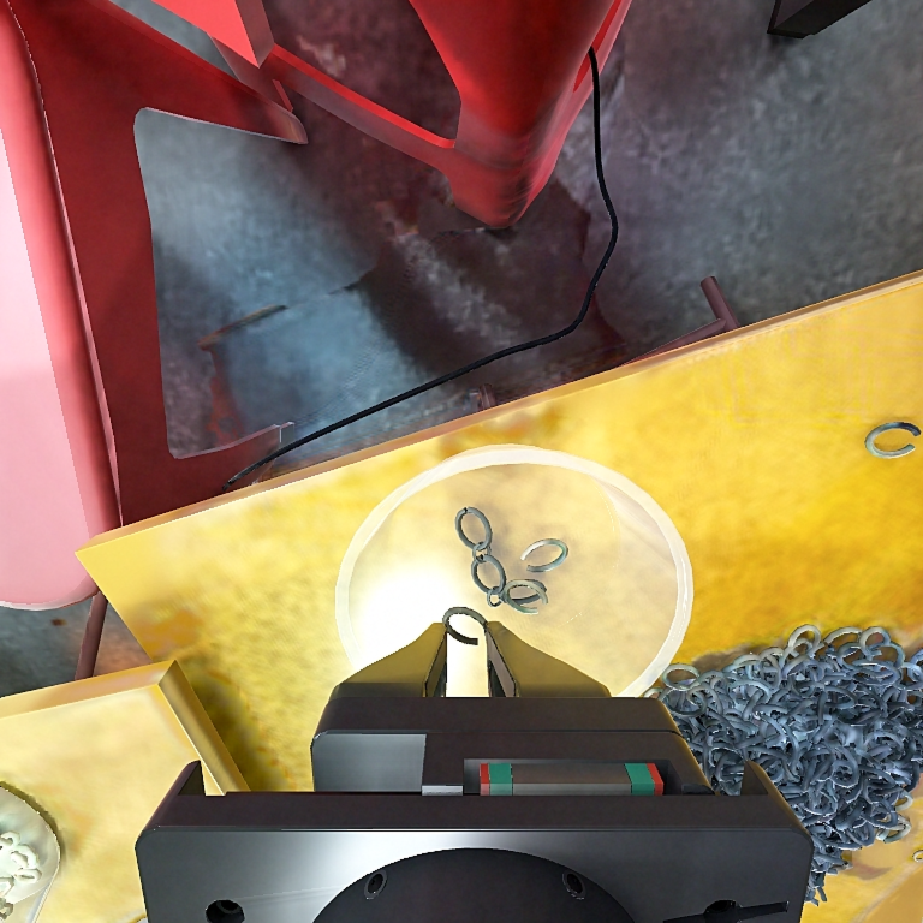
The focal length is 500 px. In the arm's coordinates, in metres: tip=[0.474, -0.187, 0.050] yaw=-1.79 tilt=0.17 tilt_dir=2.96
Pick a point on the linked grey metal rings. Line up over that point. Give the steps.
Linked grey metal rings: at (488, 528)
Spot straight below the gripper: (465, 578)
Error right in the image ≈ 0.008 m
Error up in the image ≈ 0.029 m
Image right, in the arm's axes = (cos(yaw), sin(yaw)) = (cos(-1.79), sin(-1.79)) = (-0.217, -0.976)
Image up, in the arm's axes = (-sin(yaw), cos(yaw)) = (0.976, -0.217)
Move = error right × image right + error up × image up = 0.008 × (-0.217, -0.976) + 0.029 × (0.976, -0.217) = (0.027, -0.014) m
New position = tip + move = (0.474, -0.187) + (0.027, -0.014) = (0.501, -0.201) m
Distance to move = √(0.027² + (-0.014)²) = 0.030 m
Already lined up (within 0.02 m)? 0.030 ≥ 0.02, so no
